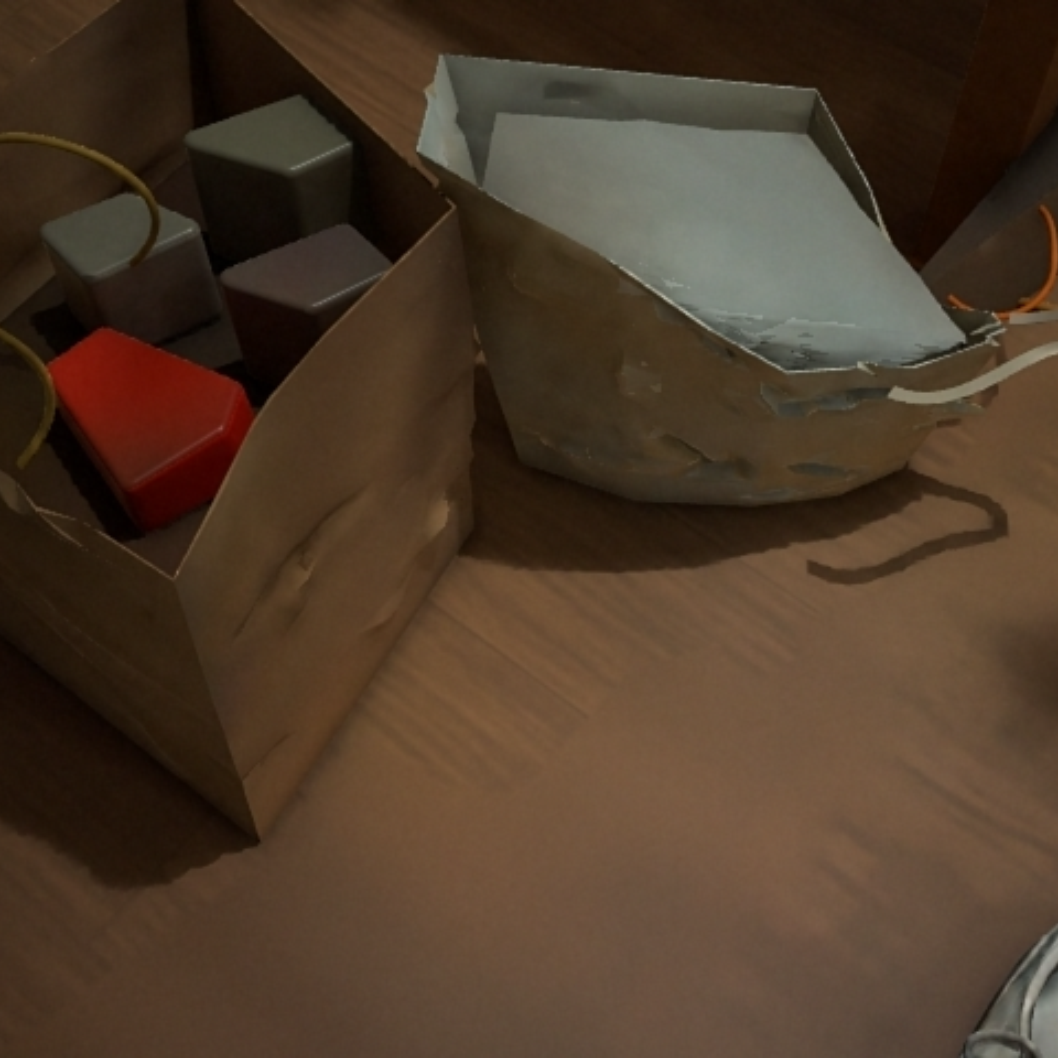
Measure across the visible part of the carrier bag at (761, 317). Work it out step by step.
Real span ≈ 26.7 cm
Endpoints: (744, 504), (783, 86)
Span in the image = √((783 − 744)² + (504 − 86)²) = 420 px
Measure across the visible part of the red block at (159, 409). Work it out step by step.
Real span ≈ 8.2 cm
Endpoints: (89, 458), (215, 372)
Span in the image = √((215 − 89)² + (458 − 372)²) = 153 px
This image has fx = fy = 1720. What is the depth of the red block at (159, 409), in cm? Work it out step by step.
Depth = focal length × real span ÷ span in the image = 1720 × 8.2 ÷ 153 = 92.2 cm
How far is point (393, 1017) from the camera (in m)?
0.997
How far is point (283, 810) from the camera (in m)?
1.061
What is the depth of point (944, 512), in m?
1.150
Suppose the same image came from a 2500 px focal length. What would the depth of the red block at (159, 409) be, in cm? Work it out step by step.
Depth = focal length × real span ÷ span in the image = 2500 × 8.2 ÷ 153 = 134.0 cm
